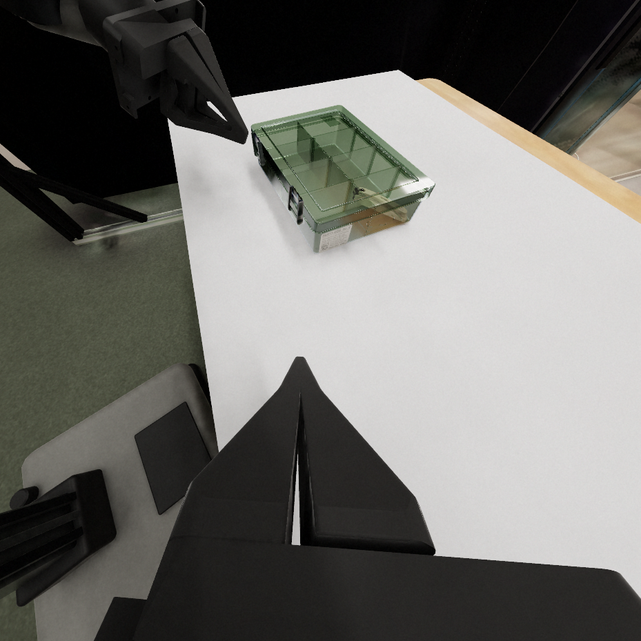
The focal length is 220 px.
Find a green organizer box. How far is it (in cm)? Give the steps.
Pixel: (334, 173)
Endpoints: (282, 202), (384, 140)
Span in the image = sqrt((384 - 282)^2 + (202 - 140)^2) = 119 px
Physical span ≈ 13.7 cm
Distance = focal length * physical span / span in the image = 220 * 13.7 / 119 = 25.3 cm
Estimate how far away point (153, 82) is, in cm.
21.3
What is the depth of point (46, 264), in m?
1.15
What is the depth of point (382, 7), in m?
0.98
